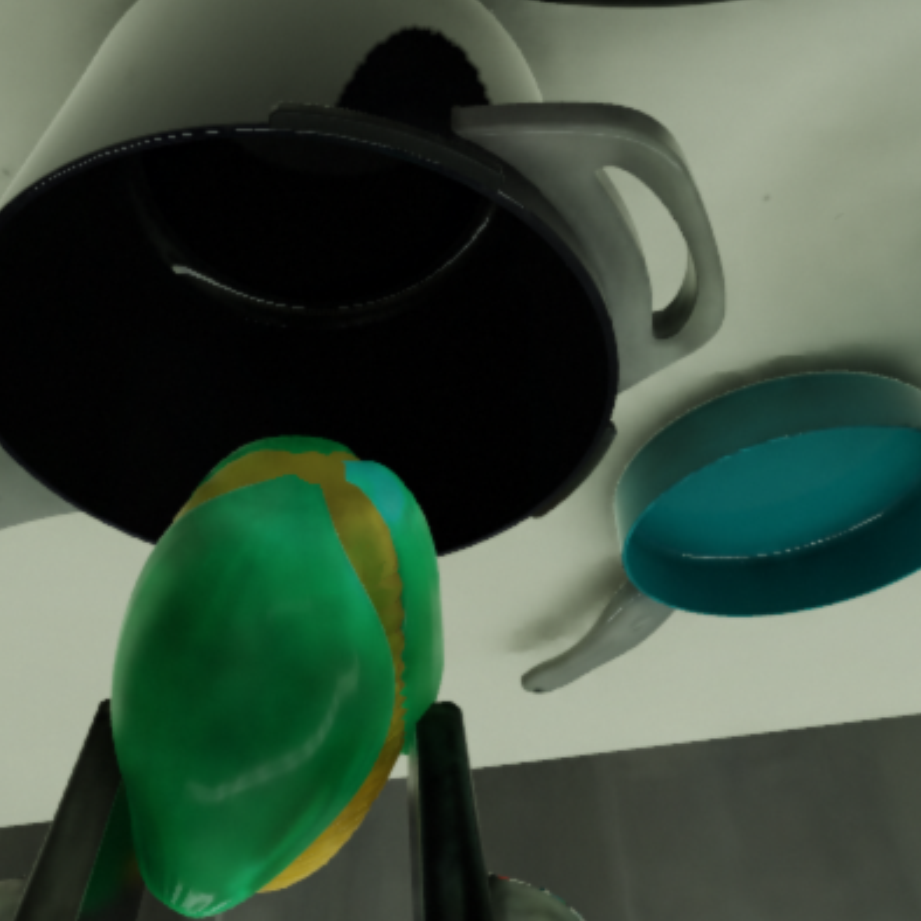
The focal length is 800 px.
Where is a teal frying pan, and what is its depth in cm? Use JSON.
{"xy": [723, 485], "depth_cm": 29.3}
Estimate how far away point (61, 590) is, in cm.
35.6
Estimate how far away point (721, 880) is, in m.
0.583
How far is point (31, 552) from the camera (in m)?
0.332
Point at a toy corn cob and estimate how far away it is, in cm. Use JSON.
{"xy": [269, 557], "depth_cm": 8.4}
